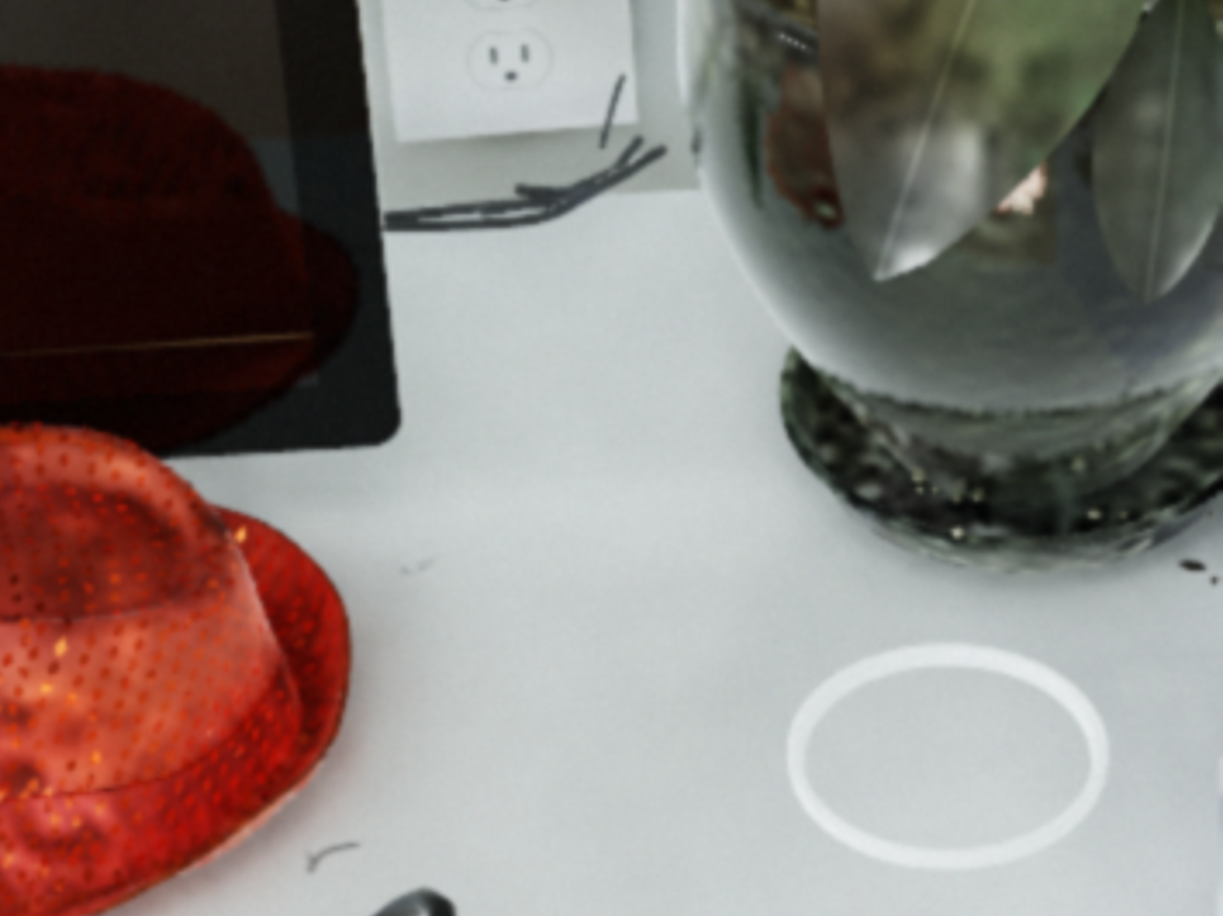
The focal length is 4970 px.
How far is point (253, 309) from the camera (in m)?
1.791
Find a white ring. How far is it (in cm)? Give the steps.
Pixel: (875, 751)
Edge pixels: (787, 755), (1108, 755)
Size in pixels = 1108 - 787 = 321 px
Physical size: about 10.8 cm
Depth = focal length * physical size / size in pixels = 4970 * 10.8 / 321 = 167.2 cm
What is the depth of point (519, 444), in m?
1.863
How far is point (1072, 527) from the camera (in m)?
1.782
